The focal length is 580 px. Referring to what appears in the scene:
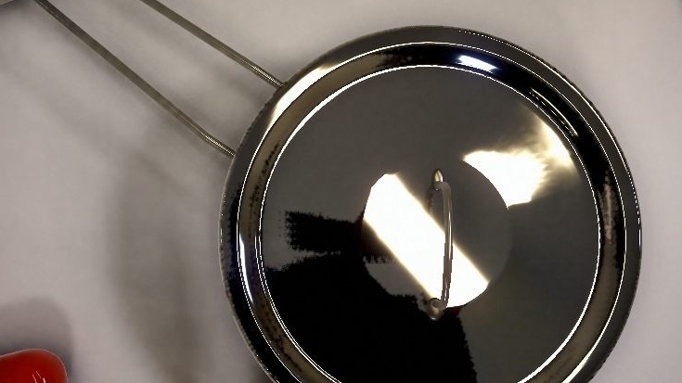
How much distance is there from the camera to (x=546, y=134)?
0.139 metres

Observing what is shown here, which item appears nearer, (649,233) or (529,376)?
(529,376)

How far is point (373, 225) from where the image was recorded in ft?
0.440

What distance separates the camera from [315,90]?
13.6cm

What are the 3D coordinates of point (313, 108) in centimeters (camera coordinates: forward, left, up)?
(13.8, 0.7, 2.0)

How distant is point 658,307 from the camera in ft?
0.541

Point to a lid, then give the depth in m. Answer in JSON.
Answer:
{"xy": [358, 245], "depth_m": 0.134}

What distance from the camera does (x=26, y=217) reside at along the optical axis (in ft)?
0.522

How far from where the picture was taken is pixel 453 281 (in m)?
0.134

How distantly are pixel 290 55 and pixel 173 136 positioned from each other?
0.132 ft

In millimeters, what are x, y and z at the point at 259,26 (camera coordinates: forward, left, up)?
(165, 23, 47)

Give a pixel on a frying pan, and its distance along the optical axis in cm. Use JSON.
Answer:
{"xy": [58, 14], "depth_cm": 13.9}

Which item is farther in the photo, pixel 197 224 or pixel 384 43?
pixel 197 224

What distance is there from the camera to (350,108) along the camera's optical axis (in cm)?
13.8

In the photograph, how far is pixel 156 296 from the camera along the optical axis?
159 millimetres

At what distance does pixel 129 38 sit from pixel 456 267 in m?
0.110

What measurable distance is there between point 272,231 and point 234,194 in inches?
0.49

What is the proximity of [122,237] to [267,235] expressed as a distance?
4.9cm
